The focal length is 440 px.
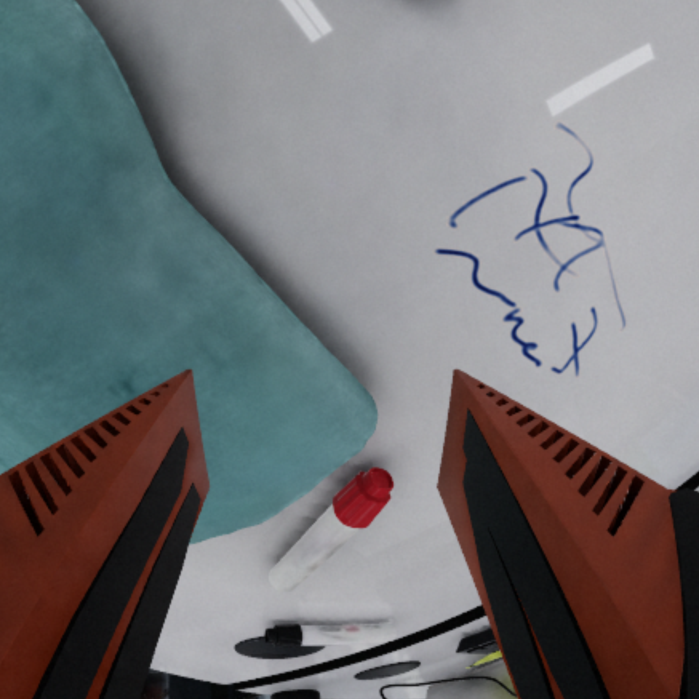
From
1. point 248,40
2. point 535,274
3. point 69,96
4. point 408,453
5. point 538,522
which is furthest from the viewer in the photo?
point 408,453

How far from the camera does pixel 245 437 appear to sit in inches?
5.42

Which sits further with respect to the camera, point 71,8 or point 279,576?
point 279,576

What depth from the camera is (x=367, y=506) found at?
18.5 cm

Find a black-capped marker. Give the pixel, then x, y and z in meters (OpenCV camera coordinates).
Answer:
[290,632], at (-0.045, 0.229, 0.304)

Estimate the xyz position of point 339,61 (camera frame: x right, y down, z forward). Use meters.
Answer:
(-0.002, -0.077, 0.100)

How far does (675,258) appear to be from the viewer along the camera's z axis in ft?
0.530

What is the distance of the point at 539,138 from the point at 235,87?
94 millimetres

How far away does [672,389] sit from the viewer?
0.222m

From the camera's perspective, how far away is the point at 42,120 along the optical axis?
70 mm

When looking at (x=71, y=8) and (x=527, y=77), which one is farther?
(x=527, y=77)

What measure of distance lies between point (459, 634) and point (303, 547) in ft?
1.111

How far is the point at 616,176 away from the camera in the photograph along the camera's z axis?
134mm

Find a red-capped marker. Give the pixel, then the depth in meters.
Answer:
(375,495), 0.185 meters

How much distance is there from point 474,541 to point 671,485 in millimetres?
389

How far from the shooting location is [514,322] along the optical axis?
165 millimetres

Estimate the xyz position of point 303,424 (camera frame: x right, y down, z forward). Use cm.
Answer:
(-1.5, 2.5, 14.4)

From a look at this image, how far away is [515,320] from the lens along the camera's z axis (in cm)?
16.5

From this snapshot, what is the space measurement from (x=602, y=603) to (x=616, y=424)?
0.241 meters
